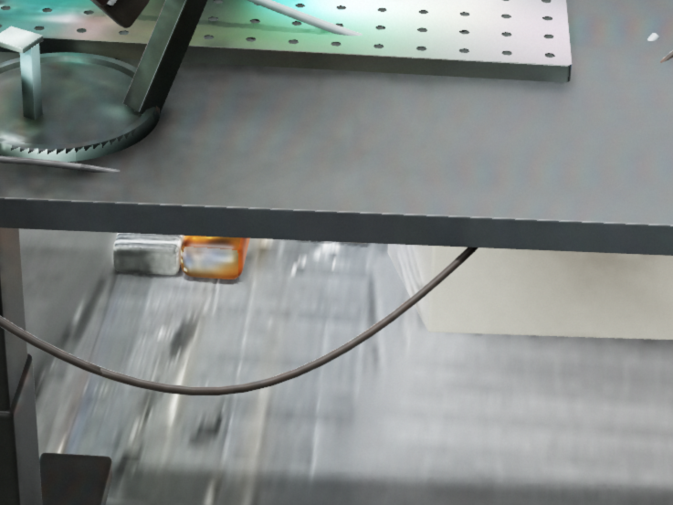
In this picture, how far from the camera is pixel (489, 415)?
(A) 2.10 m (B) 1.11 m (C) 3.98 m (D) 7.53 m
A
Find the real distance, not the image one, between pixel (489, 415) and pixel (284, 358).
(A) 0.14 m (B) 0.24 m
B
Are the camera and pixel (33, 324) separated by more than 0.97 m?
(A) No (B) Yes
B
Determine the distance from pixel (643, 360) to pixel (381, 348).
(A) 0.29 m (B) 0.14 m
A
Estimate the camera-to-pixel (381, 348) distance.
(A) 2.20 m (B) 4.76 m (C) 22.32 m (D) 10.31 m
A
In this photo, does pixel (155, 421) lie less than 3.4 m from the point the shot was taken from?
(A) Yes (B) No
A
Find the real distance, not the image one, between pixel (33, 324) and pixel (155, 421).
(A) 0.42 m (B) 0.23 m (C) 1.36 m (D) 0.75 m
B
